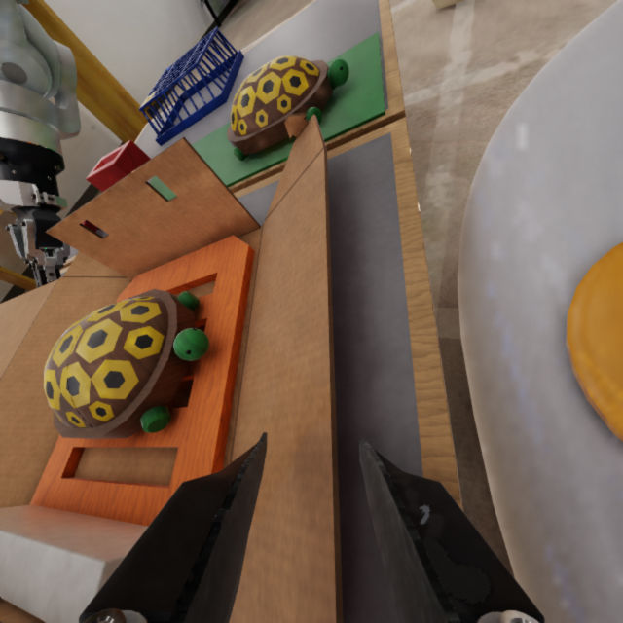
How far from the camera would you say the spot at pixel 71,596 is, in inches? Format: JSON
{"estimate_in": 3.6}

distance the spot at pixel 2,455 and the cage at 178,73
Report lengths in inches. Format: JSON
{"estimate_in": 22.9}

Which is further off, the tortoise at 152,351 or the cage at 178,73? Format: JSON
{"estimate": "cage"}

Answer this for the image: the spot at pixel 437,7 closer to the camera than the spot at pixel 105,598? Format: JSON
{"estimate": false}

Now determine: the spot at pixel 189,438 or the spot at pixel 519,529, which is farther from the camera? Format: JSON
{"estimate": "spot at pixel 189,438"}

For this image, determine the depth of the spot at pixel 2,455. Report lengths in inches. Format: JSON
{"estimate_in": 8.4}

